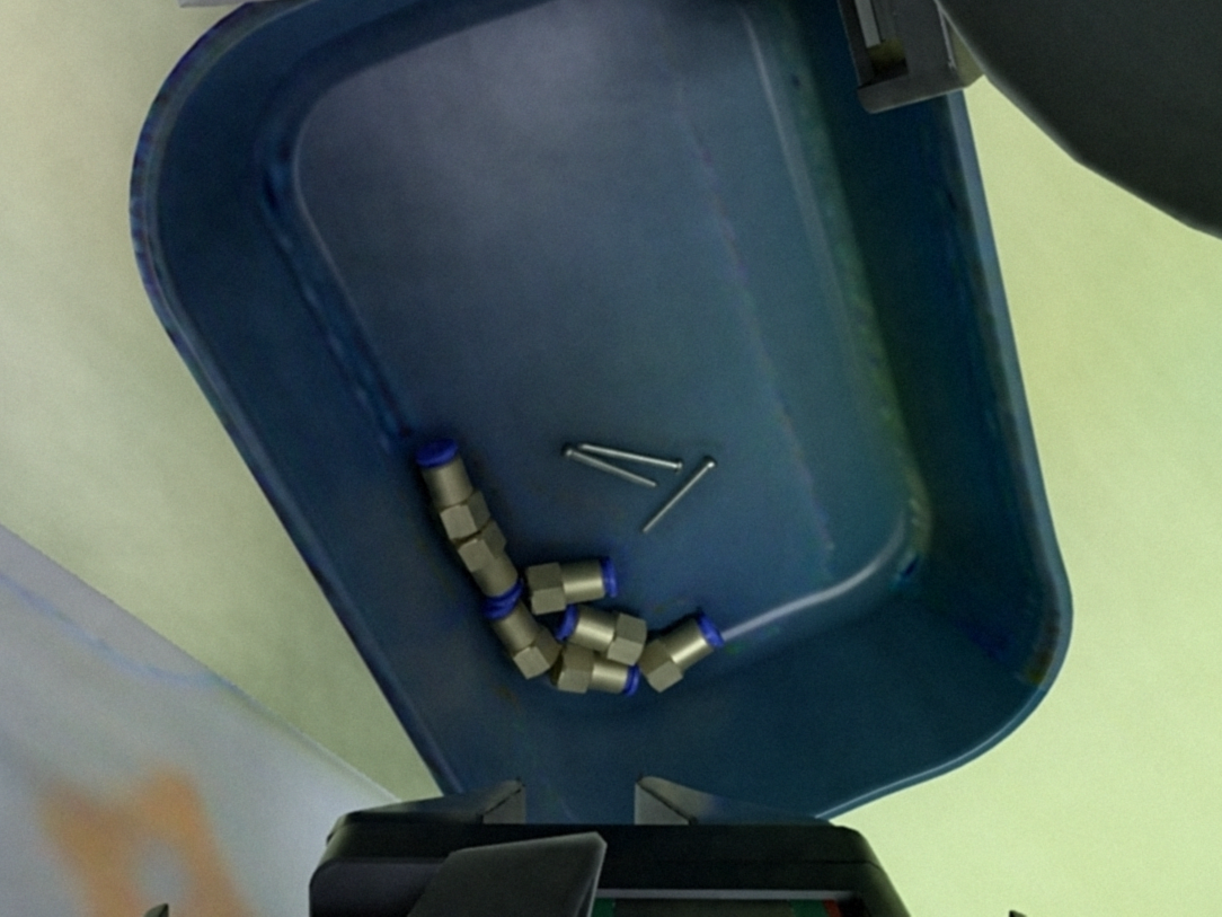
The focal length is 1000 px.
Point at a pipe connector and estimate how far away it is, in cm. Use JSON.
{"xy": [449, 497], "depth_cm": 29.2}
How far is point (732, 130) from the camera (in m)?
0.272
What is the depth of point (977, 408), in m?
0.253
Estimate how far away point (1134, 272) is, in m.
0.302
